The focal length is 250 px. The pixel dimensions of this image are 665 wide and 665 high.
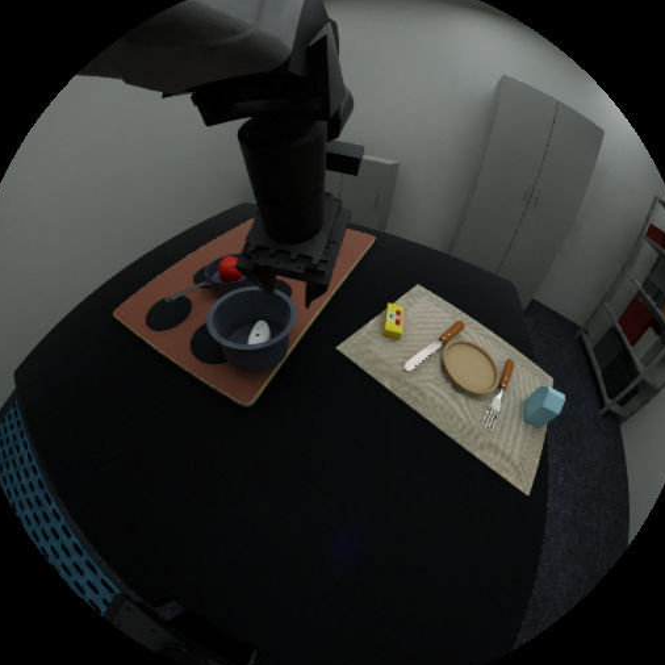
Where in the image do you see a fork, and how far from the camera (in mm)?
(497, 398), 370 mm

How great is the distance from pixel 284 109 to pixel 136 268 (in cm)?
70.4

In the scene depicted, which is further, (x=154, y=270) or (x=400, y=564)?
(x=154, y=270)

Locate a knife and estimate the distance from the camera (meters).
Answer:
(451,331), 0.466 meters

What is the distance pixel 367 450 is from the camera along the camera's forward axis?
30.6 centimetres

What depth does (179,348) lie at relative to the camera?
1.217 feet

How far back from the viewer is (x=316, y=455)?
0.295 meters

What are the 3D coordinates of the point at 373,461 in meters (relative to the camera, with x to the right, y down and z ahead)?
(0.054, 0.168, 0.295)

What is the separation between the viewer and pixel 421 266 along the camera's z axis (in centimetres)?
66.9

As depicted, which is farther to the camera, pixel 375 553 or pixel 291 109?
pixel 375 553

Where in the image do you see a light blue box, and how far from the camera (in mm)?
[539,408], 307 mm

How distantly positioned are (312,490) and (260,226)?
0.974 ft

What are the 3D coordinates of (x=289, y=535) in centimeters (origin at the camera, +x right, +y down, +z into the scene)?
(-4.9, 23.2, 21.9)

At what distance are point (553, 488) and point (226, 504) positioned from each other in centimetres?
163.4

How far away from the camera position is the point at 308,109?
0.299ft

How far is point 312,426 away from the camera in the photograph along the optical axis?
323mm

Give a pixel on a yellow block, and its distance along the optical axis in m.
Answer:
(396, 320), 0.456 m

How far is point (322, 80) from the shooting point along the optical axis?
0.241ft

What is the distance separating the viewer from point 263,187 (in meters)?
0.144

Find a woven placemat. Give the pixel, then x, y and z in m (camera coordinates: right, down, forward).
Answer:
(515, 438), at (0.309, 0.178, 0.318)

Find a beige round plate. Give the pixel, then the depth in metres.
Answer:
(479,366), 0.416 metres

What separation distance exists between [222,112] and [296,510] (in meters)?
0.371

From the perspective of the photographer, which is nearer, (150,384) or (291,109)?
(291,109)
